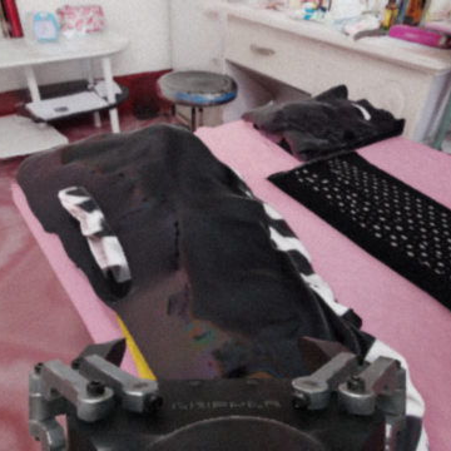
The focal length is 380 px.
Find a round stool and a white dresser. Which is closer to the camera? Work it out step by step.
Round stool: at (189, 94), depth ≈ 142.6 cm
White dresser: at (301, 65), depth ≈ 123.6 cm
Comparison: 123.6 < 142.6
Closer: white dresser
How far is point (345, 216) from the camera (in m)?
0.61
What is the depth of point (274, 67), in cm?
134.1
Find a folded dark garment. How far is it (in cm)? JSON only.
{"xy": [331, 112], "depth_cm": 84.4}
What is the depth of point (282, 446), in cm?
7.7
